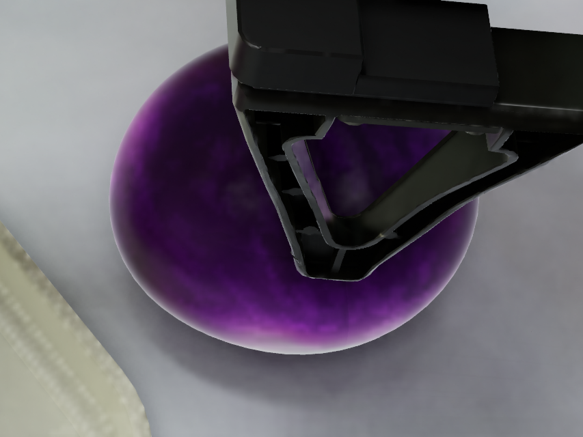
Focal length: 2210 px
How much distance separates the camera from the point at (467, 216)?
0.480 metres
Is distance camera to the point at (29, 373) smaller than 0.74 metres? Reply YES or NO.
YES
At what distance from the camera does the point at (579, 93) appear?
0.370 metres
Depth estimate for the point at (184, 250), please.
0.465 metres
What depth does the camera see the point at (288, 321) at?
0.464 metres
Estimate the distance from the camera to the point at (415, 236).
0.414 metres
